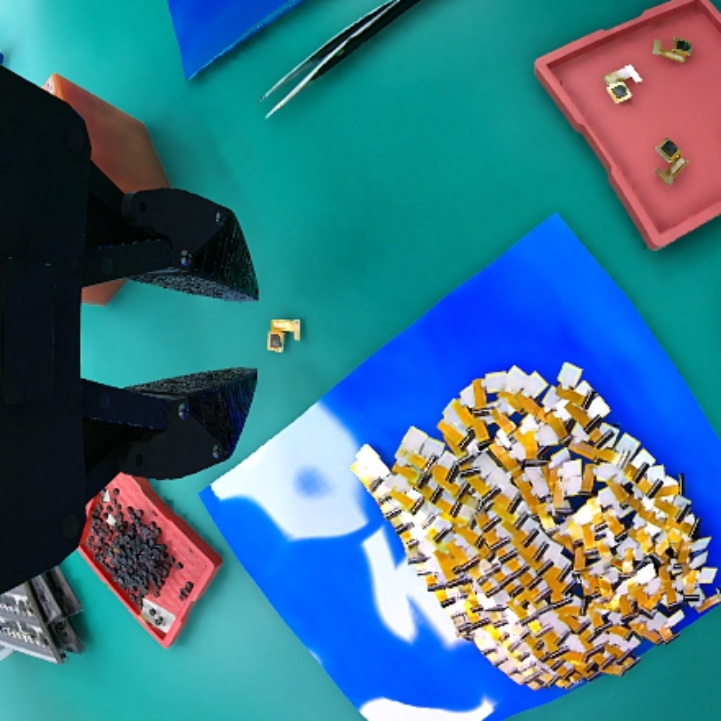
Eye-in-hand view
- the red tray near x=136, y=494 horizontal side vs hand: left
- the spot at x=346, y=10 left/right of gripper: right
- required lateral move for the spot at x=15, y=612: left
- the spot at x=269, y=18 side relative to gripper (left/right): left
- the red tray near x=136, y=494 offset from the gripper tips along pointing direction (centimeters): 3.4
- fingertip plane to the spot at x=346, y=10 (centimeters): 1.9
